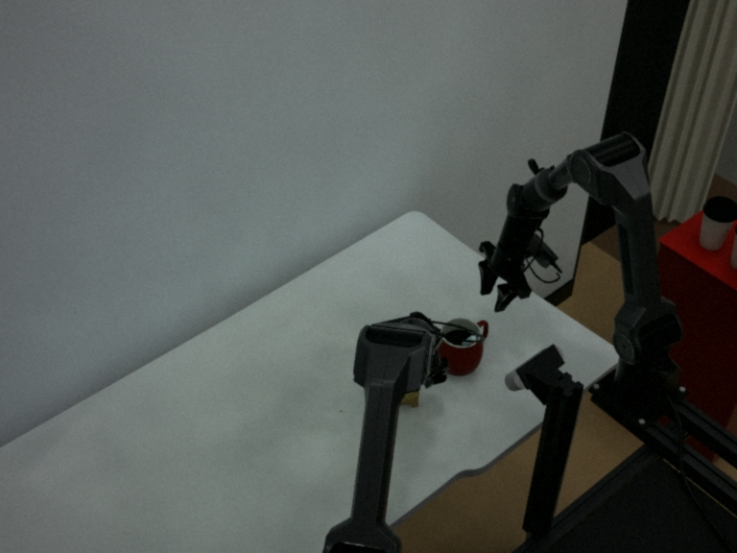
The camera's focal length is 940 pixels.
range to the paper cup located at (726, 210): 2.2 metres.
the point at (574, 241) depth value: 2.9 metres.
the point at (177, 345) distance from lens: 1.9 metres.
